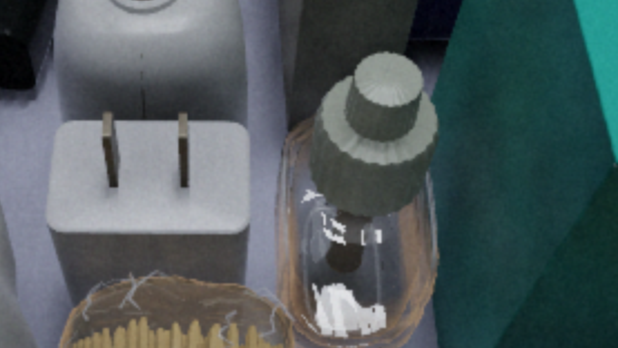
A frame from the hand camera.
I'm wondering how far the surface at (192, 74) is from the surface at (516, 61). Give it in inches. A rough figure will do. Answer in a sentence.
The 3D distance between the surface at (516, 61) and the surface at (192, 74) comes to 2 in.

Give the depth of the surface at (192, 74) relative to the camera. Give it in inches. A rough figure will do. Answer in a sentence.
From where the picture was taken, the surface at (192, 74) is about 7 in away.

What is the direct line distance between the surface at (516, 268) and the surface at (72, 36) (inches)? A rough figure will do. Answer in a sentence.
The real-world distance between the surface at (516, 268) and the surface at (72, 36) is approximately 3 in.

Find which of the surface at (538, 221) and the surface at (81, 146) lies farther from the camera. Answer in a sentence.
When the surface at (538, 221) and the surface at (81, 146) are compared by camera distance, the farther is the surface at (81, 146).

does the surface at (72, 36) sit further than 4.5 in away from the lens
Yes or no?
Yes

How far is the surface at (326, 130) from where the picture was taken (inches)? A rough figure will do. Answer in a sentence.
The surface at (326, 130) is at a depth of 6 in.

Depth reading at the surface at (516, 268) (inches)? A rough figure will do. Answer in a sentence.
The photo places the surface at (516, 268) at a depth of 6 in.

